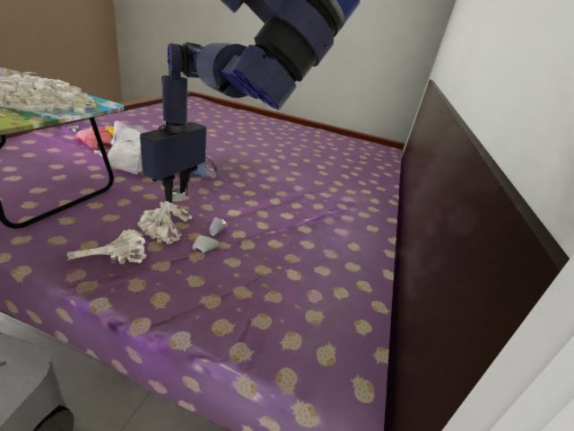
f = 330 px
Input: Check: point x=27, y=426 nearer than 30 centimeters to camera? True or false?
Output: false
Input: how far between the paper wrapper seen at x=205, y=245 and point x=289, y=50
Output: 66.1 centimeters
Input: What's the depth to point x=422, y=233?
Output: 81.8 centimeters
